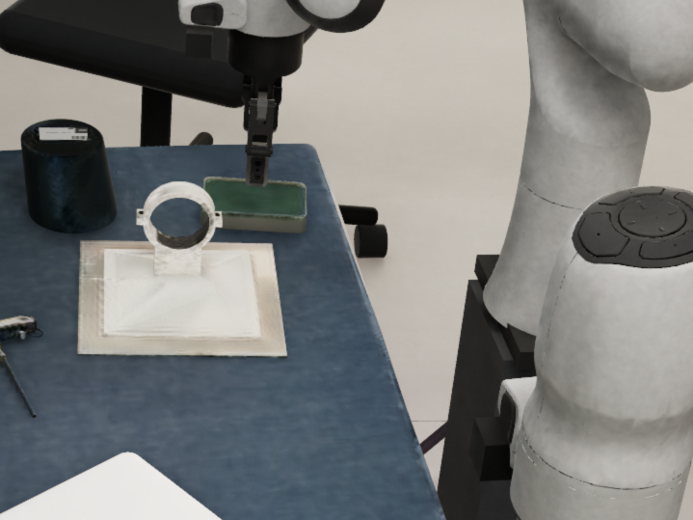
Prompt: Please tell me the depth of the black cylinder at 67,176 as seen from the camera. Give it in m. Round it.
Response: 1.8 m

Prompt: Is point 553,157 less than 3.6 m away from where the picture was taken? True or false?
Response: True

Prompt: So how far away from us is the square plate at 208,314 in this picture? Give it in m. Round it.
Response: 1.7 m

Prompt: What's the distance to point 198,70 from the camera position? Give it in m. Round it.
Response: 2.8 m

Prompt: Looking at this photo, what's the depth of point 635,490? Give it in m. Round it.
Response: 0.9 m

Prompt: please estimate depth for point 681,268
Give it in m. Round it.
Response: 0.8 m

